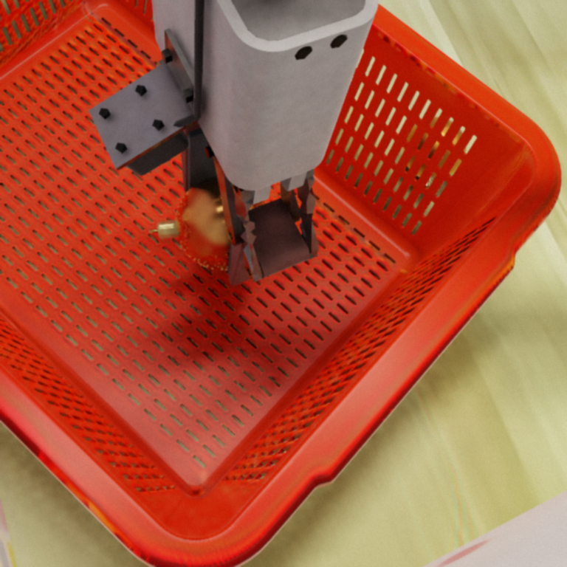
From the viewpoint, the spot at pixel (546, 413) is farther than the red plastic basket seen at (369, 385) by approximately 4.7 inches.
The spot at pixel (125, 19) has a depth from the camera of 20.0 inches.
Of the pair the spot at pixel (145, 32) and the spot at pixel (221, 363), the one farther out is the spot at pixel (145, 32).
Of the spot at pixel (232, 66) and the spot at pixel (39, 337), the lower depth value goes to the spot at pixel (232, 66).
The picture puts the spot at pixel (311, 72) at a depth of 8.7 inches.
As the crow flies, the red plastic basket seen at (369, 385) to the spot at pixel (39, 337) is 7.9 inches.
